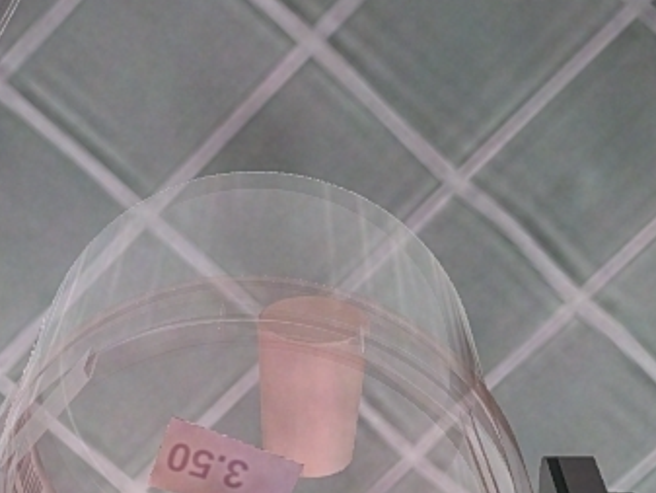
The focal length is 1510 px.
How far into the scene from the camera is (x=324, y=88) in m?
0.29

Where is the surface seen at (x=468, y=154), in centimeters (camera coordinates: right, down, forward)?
(2.7, -1.8, 29.8)

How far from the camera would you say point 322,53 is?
0.953 ft

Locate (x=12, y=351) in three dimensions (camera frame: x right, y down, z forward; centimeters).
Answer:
(-6.5, 2.2, 30.9)

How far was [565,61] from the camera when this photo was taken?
0.29 m

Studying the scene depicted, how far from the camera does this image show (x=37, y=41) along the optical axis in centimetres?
28.8

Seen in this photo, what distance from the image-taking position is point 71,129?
29.4 cm

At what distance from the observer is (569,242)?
0.30 meters

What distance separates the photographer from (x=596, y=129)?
297 mm

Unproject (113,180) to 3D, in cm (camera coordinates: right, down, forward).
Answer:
(-4.2, -1.3, 29.8)

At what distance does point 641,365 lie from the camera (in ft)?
1.03

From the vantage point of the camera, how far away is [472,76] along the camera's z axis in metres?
0.29

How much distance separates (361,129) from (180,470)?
108mm
